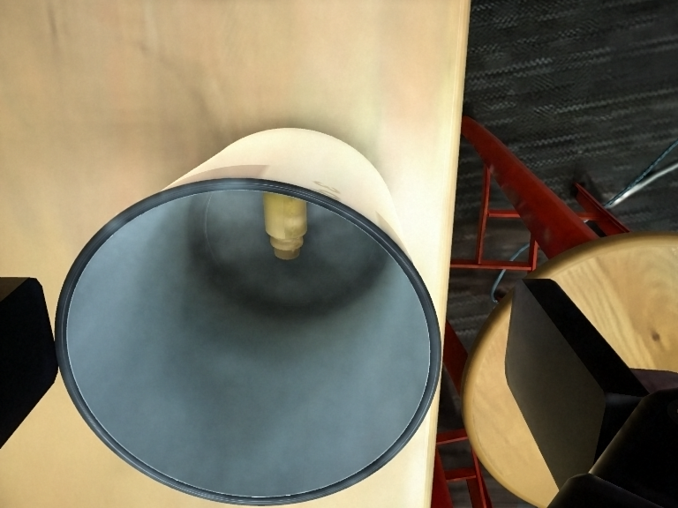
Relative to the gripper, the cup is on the left.
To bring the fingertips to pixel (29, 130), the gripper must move 3.5 inches left, 0.7 inches up and 3.1 inches forward.
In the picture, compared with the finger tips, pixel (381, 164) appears higher.
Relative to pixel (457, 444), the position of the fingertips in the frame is higher.
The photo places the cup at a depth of 7.7 inches.
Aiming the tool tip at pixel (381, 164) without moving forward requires 1.0 inches right and 0.3 inches up.
